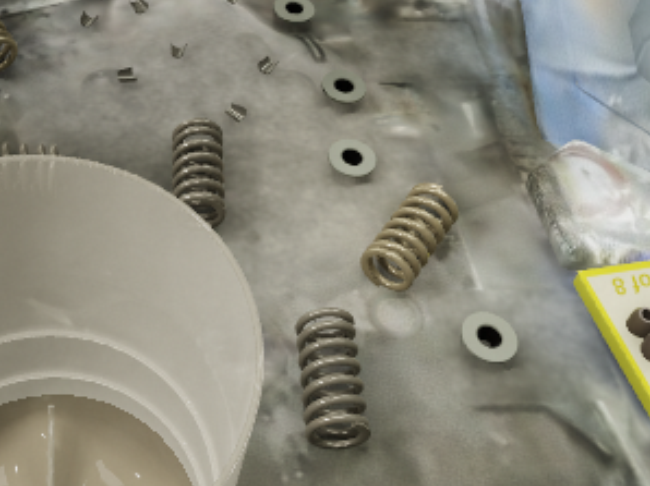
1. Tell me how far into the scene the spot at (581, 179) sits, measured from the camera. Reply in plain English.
The camera is separated from the spot at (581, 179) by 477 mm.
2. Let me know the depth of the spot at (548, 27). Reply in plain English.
The depth of the spot at (548, 27) is 500 mm.
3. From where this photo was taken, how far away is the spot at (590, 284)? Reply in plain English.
The spot at (590, 284) sits 450 mm from the camera.
